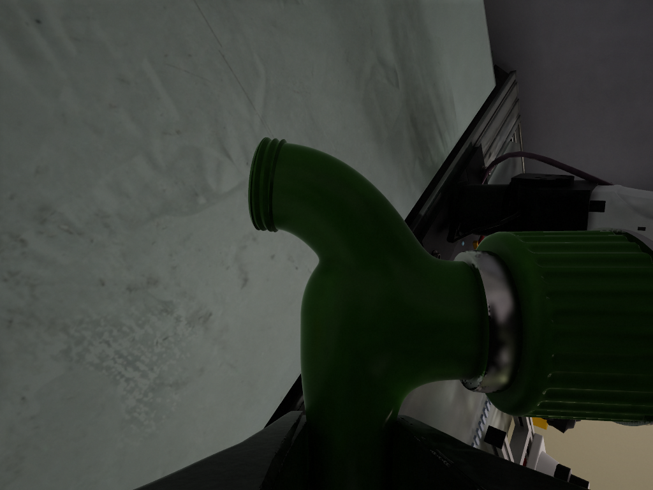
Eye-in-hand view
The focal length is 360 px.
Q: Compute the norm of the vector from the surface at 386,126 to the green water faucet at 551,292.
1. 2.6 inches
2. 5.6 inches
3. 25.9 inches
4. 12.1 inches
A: 4
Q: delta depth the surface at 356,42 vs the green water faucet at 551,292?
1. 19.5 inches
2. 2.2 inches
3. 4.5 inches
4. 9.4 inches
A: 4
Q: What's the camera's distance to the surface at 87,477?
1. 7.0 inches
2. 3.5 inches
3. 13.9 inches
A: 1
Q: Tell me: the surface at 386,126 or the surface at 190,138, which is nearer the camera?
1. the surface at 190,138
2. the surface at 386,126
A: 1
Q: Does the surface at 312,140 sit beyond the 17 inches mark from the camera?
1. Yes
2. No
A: 2
